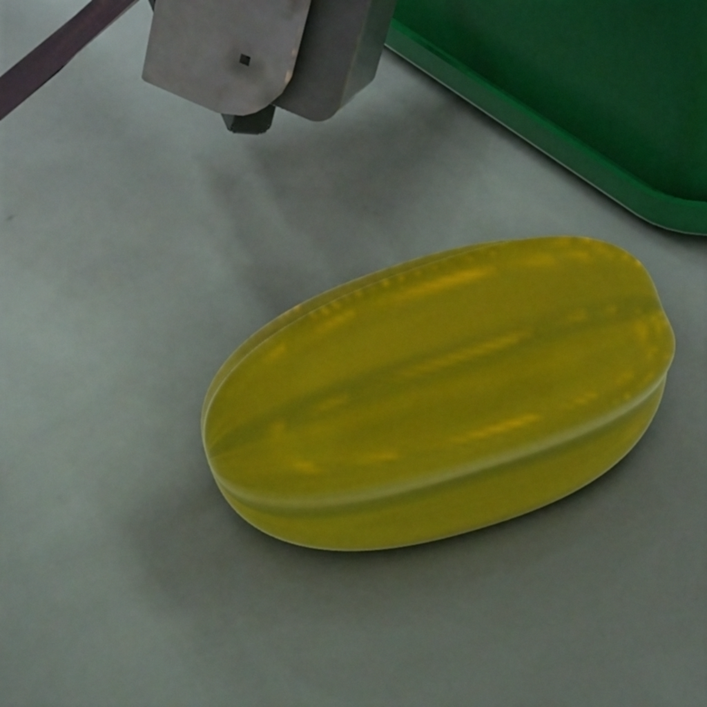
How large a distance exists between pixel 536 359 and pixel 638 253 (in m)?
0.103

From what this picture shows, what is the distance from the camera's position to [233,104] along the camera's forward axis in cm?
33.0

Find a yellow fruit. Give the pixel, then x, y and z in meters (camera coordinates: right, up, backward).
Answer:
[457,400], at (0.021, -0.010, -0.310)

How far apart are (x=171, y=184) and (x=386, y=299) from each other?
15.7cm

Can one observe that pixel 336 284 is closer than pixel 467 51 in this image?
Yes

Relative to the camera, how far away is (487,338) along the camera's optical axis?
315 millimetres

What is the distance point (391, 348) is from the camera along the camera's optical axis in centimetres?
31.3

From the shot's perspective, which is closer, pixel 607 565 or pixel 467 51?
pixel 607 565

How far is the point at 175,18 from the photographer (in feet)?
1.070

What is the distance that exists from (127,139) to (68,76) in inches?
1.86

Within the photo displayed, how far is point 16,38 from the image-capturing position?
528 mm

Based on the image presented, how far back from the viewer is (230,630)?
324 mm

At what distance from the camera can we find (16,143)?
18.77 inches

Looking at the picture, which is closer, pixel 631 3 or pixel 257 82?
pixel 257 82

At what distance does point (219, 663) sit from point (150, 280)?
0.439 ft

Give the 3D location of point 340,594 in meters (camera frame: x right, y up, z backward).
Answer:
(-0.003, -0.052, -0.328)

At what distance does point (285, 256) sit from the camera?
0.420 m

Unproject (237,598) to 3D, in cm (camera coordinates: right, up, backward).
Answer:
(-2.5, -5.3, -33.0)
